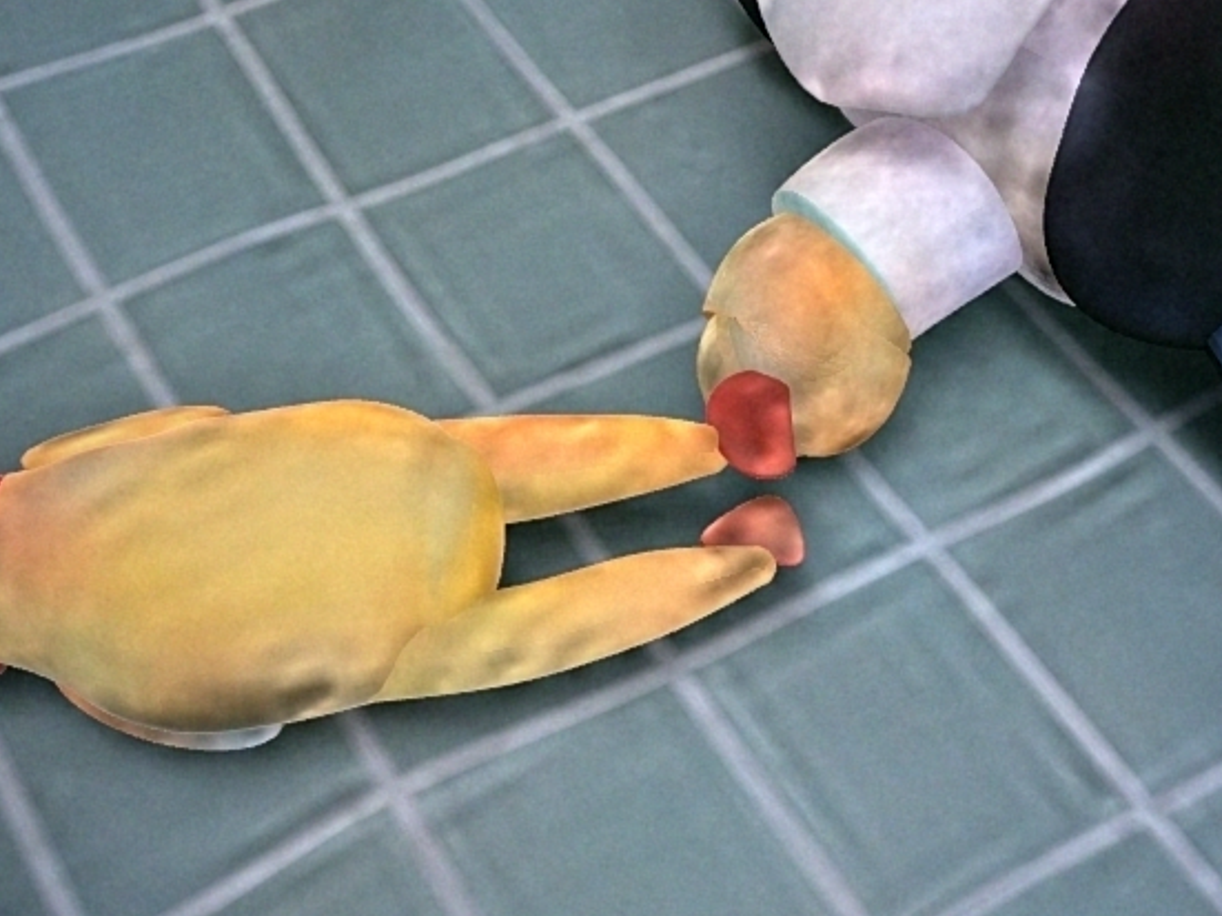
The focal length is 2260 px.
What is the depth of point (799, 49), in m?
0.288
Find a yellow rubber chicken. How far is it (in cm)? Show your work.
Position in the image: (123, 584)
Endpoints: (345, 399), (365, 705)
Size in pixels = sqrt((365 - 345)^2 + (705 - 399)^2) = 307 px
True size ≈ 3.7 cm
Distance = focal length * true size / size in pixels = 2260 * 3.7 / 307 = 27.2 cm
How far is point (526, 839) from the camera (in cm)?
26.5
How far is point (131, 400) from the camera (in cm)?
30.5
